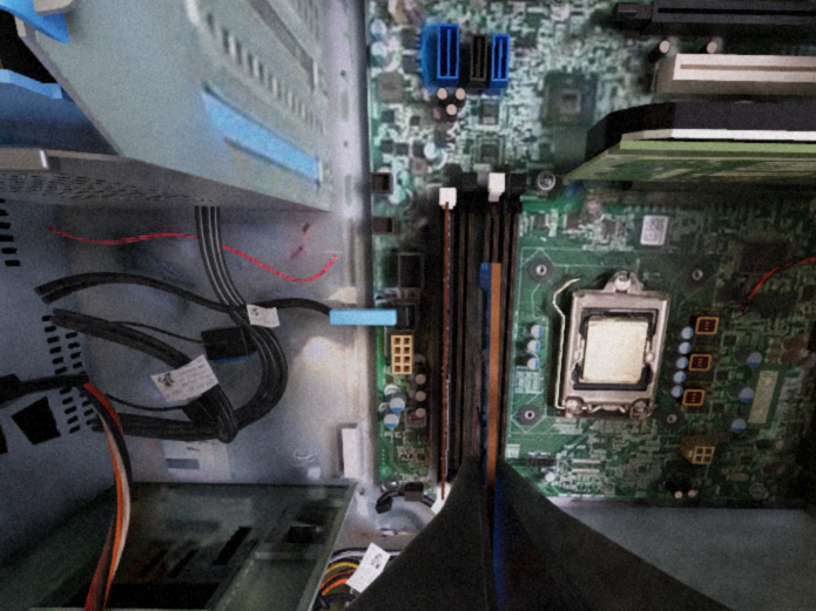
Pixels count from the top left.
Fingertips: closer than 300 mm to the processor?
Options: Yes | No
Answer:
Yes
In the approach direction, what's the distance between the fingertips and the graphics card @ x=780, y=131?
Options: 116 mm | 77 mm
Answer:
77 mm
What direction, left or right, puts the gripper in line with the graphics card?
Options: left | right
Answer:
right
